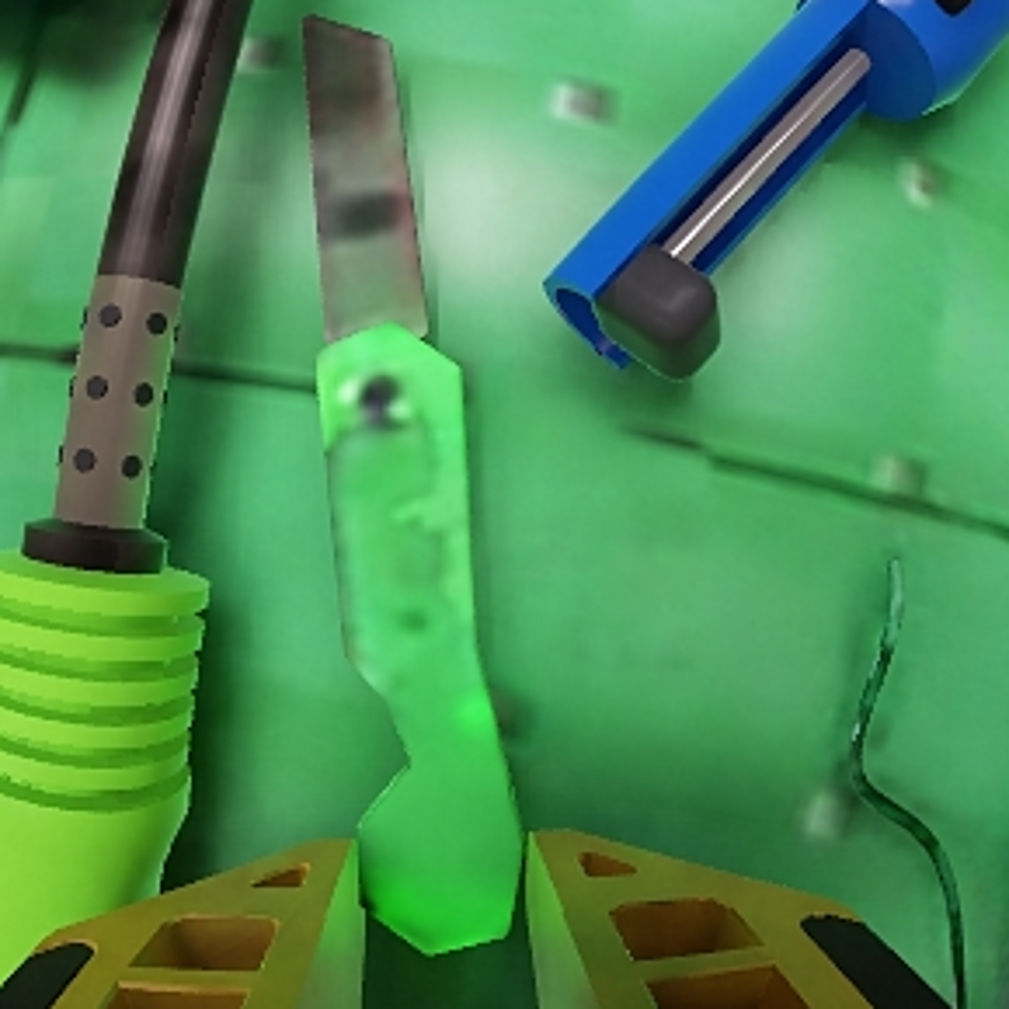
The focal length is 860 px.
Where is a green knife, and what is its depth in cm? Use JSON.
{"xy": [419, 572], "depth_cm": 9.2}
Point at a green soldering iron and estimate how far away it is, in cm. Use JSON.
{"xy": [81, 697], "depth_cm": 7.6}
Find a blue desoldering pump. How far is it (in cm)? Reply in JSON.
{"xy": [854, 36], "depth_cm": 7.4}
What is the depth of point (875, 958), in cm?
5.8
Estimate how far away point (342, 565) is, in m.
0.09
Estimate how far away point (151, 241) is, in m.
0.08
